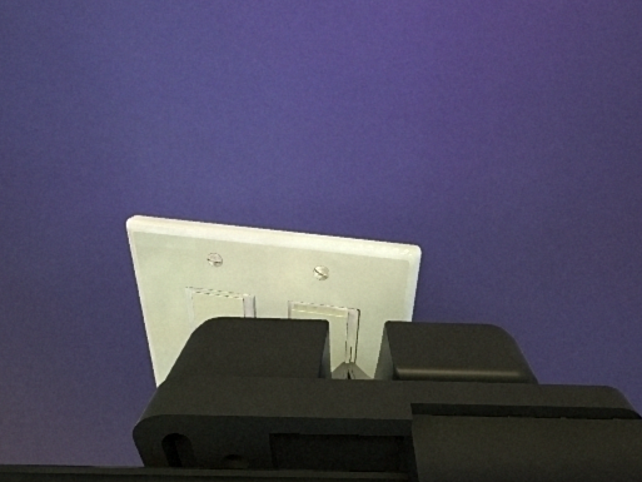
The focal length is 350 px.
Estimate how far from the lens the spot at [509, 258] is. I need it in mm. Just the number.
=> 129
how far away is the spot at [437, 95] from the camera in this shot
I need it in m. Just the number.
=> 0.112
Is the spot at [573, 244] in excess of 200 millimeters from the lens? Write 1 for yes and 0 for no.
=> 0
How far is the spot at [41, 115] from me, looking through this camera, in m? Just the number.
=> 0.151
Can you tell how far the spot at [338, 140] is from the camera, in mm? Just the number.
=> 127
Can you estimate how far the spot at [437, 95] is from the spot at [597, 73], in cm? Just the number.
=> 5.1
